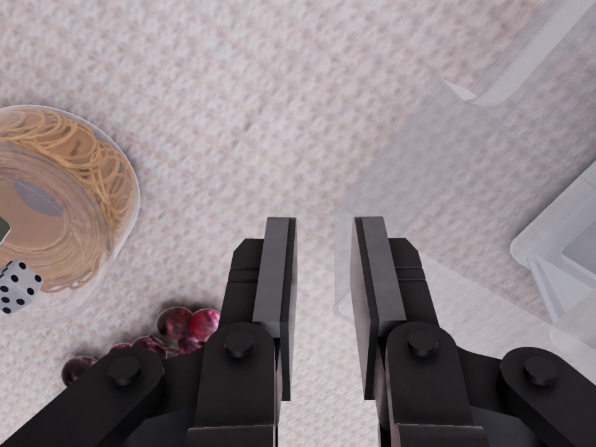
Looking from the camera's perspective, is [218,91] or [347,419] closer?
[218,91]

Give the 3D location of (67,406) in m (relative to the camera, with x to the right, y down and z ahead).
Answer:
(-0.036, 0.028, 0.094)

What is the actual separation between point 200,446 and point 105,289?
0.273 meters

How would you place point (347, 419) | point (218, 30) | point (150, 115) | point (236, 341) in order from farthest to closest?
1. point (347, 419)
2. point (150, 115)
3. point (218, 30)
4. point (236, 341)

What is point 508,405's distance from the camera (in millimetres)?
98

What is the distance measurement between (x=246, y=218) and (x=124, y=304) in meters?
0.093

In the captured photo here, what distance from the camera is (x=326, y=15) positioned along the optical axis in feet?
0.827

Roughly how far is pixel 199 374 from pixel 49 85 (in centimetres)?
20.9

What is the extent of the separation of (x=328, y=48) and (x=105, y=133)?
0.111 m

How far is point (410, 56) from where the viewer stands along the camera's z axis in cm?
26.2

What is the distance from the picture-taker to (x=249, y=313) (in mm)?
118

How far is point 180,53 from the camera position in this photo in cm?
26.2

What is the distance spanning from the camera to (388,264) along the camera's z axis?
123 millimetres

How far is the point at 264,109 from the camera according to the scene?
276 millimetres

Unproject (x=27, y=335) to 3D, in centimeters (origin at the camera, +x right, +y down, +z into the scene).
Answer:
(-15.9, 6.6, 35.8)

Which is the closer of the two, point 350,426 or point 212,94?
point 212,94

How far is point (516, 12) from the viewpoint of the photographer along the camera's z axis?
0.822ft

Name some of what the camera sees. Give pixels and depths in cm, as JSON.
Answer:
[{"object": "white die", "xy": [22, 288], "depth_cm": 23.3}]
